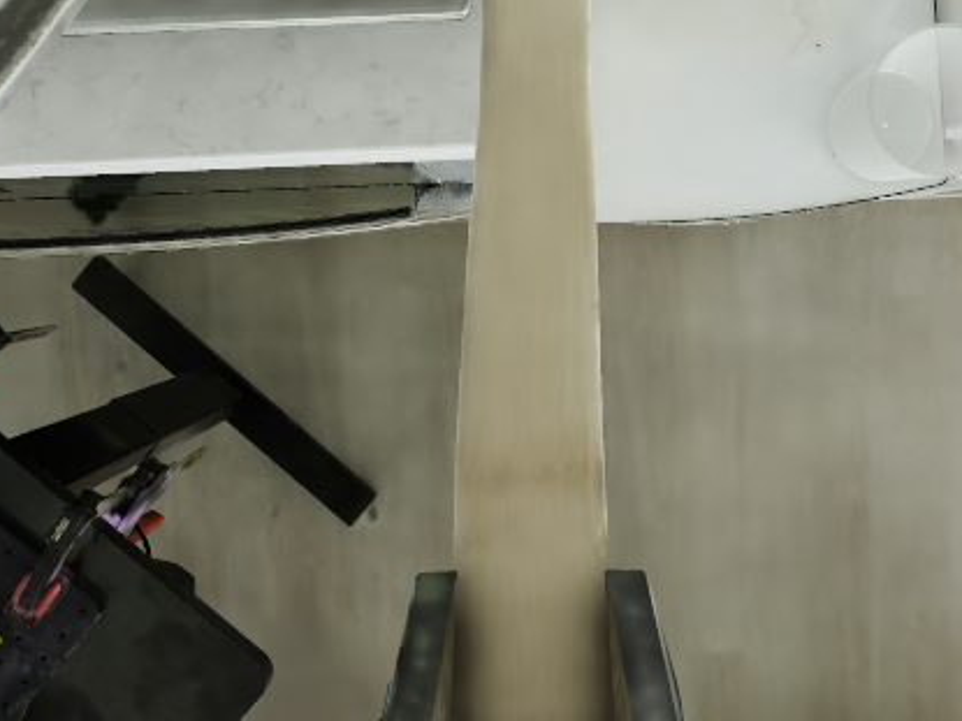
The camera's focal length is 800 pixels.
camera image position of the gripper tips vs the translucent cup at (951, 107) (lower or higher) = lower
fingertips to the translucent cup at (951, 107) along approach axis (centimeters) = 31
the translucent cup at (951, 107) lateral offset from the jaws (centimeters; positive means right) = 22
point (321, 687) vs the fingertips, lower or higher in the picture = lower
